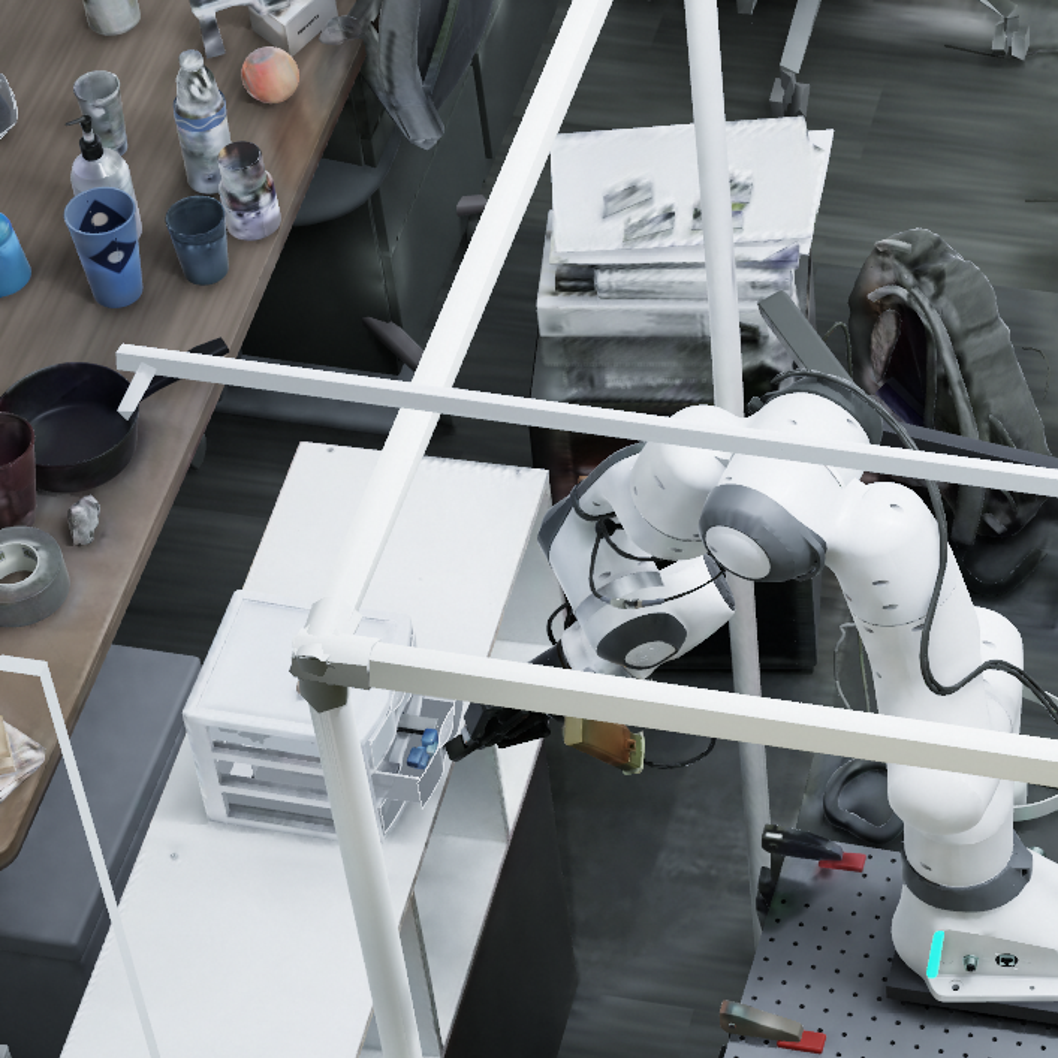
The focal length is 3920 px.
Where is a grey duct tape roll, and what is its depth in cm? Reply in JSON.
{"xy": [38, 546], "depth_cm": 447.2}
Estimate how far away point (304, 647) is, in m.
2.931
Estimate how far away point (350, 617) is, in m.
2.961
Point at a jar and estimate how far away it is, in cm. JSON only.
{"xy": [244, 166], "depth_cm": 479.9}
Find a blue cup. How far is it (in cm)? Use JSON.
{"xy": [118, 276], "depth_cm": 475.5}
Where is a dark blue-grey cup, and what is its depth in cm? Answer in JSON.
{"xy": [205, 238], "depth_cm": 476.1}
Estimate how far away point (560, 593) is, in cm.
464.4
